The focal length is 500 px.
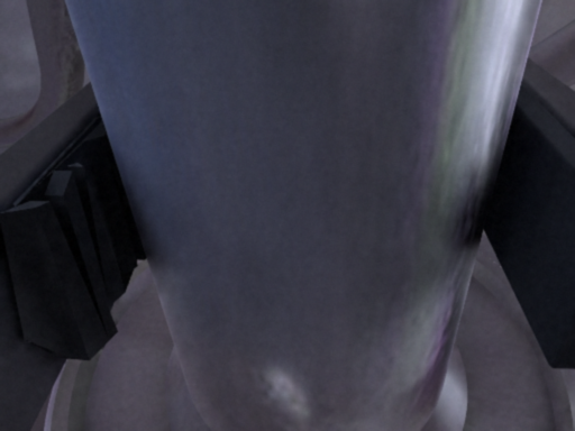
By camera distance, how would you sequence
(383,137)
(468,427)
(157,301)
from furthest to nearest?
(157,301), (468,427), (383,137)

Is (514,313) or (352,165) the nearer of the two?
(352,165)

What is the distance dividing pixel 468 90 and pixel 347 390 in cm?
4.0

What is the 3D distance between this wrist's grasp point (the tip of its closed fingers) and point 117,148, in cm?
4.1

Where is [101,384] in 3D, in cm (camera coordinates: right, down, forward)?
(-3.7, 3.4, 10.0)

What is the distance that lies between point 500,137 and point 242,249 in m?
0.03

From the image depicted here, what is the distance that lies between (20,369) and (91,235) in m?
0.01

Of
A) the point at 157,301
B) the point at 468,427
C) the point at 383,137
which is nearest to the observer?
the point at 383,137

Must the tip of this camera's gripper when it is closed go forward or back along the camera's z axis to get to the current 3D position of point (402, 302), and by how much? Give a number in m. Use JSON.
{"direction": "back", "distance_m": 0.030}

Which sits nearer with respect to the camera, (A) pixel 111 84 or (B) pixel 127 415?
(A) pixel 111 84

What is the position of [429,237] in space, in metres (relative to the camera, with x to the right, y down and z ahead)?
(0.014, 0.002, 0.051)

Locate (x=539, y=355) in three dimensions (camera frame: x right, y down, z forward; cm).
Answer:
(5.1, 2.8, 10.0)

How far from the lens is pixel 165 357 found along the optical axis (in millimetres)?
103

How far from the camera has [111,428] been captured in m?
0.09

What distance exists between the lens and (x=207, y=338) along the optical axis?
6.2 cm

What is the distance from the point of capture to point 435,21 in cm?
3.6

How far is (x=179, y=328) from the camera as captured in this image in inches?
2.66

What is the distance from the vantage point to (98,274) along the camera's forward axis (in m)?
0.06

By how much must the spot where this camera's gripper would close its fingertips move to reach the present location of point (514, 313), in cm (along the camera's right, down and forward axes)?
(4.5, 4.0, 2.3)

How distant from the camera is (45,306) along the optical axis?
48mm

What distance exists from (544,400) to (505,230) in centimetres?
5.0

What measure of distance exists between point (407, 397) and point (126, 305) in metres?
0.07

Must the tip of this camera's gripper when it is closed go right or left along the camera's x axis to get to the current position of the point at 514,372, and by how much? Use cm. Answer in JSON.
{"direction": "right", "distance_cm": 4.0}

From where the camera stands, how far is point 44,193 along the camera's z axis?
0.156 feet

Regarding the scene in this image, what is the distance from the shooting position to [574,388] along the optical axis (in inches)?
3.61

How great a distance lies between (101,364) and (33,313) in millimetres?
63
